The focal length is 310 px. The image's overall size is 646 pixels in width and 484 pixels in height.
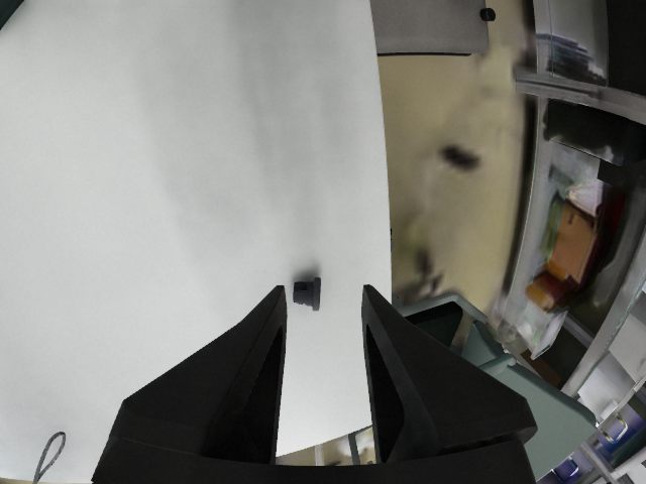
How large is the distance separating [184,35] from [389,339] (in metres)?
0.132

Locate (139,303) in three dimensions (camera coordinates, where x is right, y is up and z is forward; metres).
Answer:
(-0.099, -0.033, 0.148)

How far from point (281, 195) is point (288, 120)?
0.036 m

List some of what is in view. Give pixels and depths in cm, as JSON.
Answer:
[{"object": "dark rubber stopper", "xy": [308, 297], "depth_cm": 16.3}]

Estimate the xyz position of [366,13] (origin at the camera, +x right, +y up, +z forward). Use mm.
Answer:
(20, 105, 117)

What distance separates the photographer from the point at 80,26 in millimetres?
80

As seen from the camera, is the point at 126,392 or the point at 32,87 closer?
the point at 32,87

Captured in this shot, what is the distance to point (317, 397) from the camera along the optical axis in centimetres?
23.6

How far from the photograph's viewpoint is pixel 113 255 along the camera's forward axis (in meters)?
0.132

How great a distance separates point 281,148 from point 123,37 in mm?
88

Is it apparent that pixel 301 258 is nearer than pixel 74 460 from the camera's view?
Yes

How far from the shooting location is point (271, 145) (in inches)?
5.29

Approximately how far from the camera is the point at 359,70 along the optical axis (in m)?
0.129

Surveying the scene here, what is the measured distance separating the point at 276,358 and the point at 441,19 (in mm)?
849

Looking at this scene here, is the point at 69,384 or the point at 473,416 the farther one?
the point at 69,384

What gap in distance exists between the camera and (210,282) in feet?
0.514

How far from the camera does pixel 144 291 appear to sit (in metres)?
0.146

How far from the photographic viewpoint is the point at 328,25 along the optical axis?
0.115 meters
